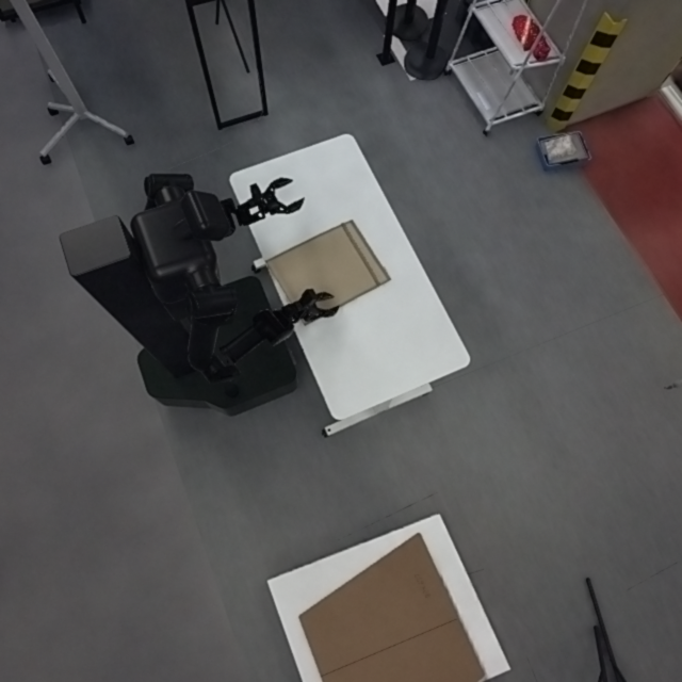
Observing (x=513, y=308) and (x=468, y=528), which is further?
(x=513, y=308)

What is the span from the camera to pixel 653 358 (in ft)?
10.096

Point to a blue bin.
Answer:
(549, 160)

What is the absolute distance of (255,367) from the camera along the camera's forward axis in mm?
2663

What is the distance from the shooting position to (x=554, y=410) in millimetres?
2964

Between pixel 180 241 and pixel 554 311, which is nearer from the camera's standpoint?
pixel 180 241

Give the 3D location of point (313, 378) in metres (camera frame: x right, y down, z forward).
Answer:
(-0.146, 0.203, 2.981)

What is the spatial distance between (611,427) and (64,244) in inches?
106.55

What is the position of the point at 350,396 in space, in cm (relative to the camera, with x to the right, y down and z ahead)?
(3.5, 21.7, 214.9)

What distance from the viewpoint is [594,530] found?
2.771 meters

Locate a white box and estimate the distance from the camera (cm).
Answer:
(324,572), 258.1 cm

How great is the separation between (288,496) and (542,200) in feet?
7.541

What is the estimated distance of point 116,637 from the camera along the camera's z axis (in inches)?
100.48

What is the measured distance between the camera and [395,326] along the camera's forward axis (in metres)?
2.245

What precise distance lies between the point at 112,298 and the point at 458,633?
2.063m

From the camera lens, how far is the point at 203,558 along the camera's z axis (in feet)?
8.768

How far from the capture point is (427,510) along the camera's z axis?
2.776 m

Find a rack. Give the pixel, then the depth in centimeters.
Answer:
[508, 51], 315.9 centimeters

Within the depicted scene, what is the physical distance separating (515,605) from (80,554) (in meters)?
2.095

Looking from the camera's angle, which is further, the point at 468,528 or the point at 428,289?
the point at 468,528
